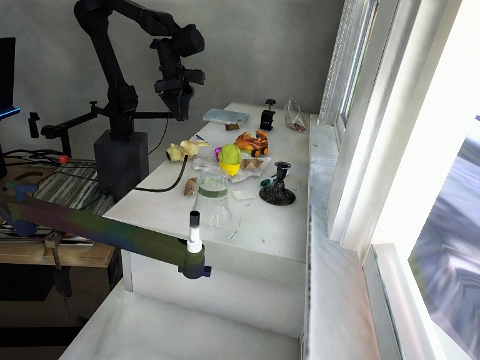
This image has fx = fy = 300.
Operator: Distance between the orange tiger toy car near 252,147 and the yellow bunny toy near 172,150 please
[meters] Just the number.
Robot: 0.251
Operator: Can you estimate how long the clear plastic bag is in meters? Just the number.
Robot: 0.134
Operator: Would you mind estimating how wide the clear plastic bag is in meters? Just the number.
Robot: 0.085
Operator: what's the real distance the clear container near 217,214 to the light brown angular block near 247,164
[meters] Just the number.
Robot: 0.282
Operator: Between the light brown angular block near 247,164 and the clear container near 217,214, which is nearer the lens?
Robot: clear container
